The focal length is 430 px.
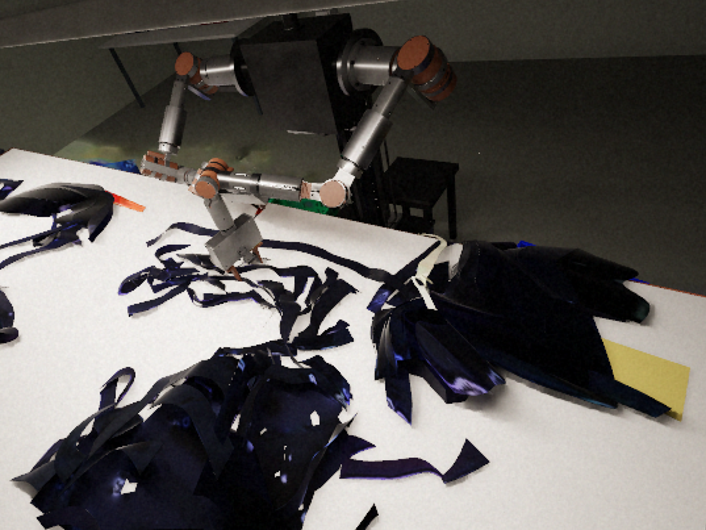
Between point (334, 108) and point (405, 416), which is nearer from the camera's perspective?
point (405, 416)

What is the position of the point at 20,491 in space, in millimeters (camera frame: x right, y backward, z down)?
(-832, -974, 568)

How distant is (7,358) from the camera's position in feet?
4.321

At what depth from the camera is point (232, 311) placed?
50.41 inches

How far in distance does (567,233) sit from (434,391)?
1.625m

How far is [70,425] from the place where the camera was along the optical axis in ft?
3.566

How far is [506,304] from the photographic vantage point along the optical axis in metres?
1.031

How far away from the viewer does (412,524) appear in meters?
0.812

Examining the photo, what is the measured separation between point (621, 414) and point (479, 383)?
0.893ft

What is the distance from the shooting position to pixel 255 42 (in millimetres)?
1246

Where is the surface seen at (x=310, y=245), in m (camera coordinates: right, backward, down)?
(-0.142, -1.409, -0.064)

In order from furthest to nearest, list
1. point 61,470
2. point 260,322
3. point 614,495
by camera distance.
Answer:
point 260,322, point 61,470, point 614,495

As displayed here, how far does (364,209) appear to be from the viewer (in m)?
1.954

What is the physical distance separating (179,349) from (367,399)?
22.92 inches

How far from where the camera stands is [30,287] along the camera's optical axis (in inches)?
62.12

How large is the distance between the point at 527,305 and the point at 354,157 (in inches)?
20.71

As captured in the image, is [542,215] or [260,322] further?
[542,215]
